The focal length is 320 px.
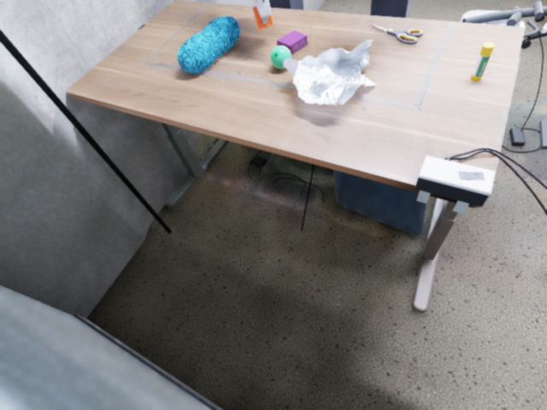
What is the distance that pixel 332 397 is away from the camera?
1276 mm

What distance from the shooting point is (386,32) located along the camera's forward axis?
112.0 centimetres

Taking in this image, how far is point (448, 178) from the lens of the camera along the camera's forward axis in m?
0.705

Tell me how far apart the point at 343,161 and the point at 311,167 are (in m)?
1.128

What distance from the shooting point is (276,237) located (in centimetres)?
172.2

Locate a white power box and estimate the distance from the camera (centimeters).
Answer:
(442, 180), 70.5 centimeters

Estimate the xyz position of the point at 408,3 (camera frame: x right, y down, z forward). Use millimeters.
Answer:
(537, -797, 1279)

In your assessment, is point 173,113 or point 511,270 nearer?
point 173,113

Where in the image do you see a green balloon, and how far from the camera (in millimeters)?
(277, 56), 1058 millimeters

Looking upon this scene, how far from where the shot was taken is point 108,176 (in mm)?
1563

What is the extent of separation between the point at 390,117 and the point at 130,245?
4.862 feet

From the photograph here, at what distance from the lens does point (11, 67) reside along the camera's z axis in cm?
109.4

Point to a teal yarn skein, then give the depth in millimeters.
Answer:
(197, 61), 1125 millimeters

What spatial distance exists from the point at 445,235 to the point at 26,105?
164.6 cm

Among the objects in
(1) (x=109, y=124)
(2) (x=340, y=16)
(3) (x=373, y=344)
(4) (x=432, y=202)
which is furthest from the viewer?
(4) (x=432, y=202)

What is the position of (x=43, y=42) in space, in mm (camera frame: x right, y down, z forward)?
(-823, -582, 1154)

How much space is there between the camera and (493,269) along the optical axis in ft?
4.755

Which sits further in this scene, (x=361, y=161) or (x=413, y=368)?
(x=413, y=368)

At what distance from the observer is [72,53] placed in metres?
1.250

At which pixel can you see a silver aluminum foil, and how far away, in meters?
(315, 77), 1.003 meters

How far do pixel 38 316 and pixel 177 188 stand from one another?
41.67 inches
